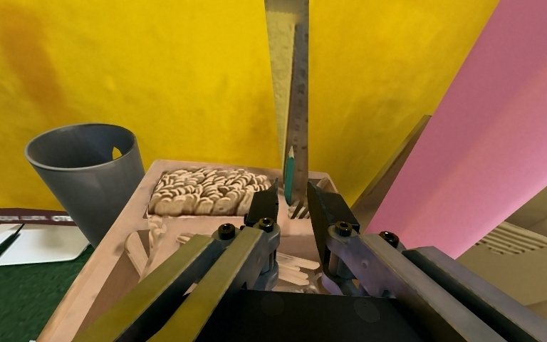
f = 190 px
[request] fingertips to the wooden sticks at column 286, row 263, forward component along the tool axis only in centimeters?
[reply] about 1.7 cm
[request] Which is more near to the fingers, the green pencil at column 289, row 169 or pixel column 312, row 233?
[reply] the green pencil at column 289, row 169
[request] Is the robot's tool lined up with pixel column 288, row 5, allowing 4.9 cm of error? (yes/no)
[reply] no
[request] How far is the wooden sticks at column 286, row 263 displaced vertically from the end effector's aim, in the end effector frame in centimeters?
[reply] down: 9.0 cm
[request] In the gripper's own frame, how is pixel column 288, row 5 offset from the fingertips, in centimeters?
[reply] left: 0.5 cm, up: 10.5 cm, forward: 0.6 cm
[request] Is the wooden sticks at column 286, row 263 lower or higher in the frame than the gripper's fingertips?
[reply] lower
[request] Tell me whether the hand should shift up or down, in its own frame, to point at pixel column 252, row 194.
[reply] down
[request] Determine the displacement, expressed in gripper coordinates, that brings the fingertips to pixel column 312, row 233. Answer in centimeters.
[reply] right: 1.9 cm, down: 4.7 cm, forward: 0.7 cm
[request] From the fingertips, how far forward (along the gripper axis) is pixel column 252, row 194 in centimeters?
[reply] about 2.0 cm
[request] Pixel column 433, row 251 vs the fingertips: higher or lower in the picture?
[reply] lower
